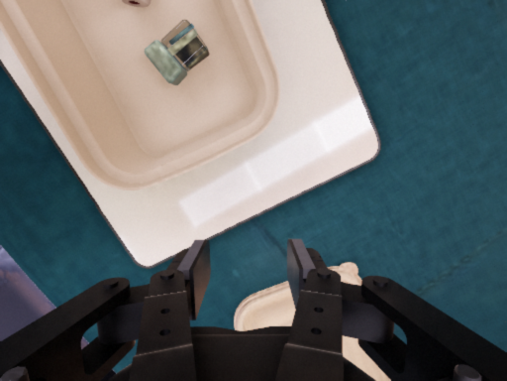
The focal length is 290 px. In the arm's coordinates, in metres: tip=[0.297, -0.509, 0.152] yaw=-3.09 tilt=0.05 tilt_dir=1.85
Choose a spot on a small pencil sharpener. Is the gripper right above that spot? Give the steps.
Small pencil sharpener: at (164, 56)
Where the gripper would land: (249, 207)
Error right in the image ≈ -0.052 m
Error up in the image ≈ 0.109 m
Image right, in the arm's axes = (cos(yaw), sin(yaw)) = (cos(-3.09), sin(-3.09)) = (-0.999, -0.052)
Image up, in the arm's axes = (-sin(yaw), cos(yaw)) = (0.052, -0.999)
Move = error right × image right + error up × image up = -0.052 × (-0.999, -0.052) + 0.109 × (0.052, -0.999) = (0.058, -0.106) m
New position = tip + move = (0.297, -0.509) + (0.058, -0.106) = (0.355, -0.615) m
Distance to move = √(0.058² + (-0.106)²) = 0.121 m
Lined up (within 0.02 m)? 0.121 ≥ 0.02, so no
